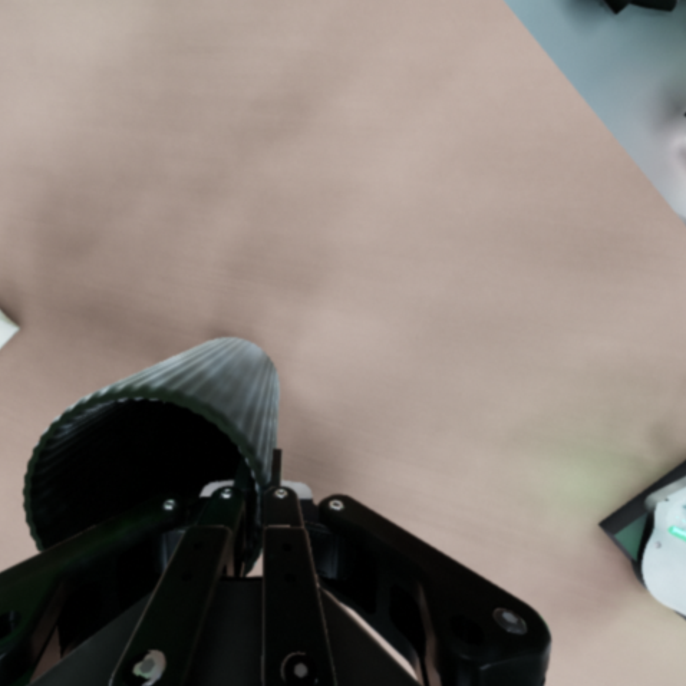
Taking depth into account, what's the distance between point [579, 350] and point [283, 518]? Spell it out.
Forty-one centimetres.
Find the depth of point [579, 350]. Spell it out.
Forty-one centimetres.
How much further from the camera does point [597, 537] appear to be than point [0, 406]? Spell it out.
Nineteen centimetres.
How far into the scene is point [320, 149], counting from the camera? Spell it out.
Thirty-two centimetres.
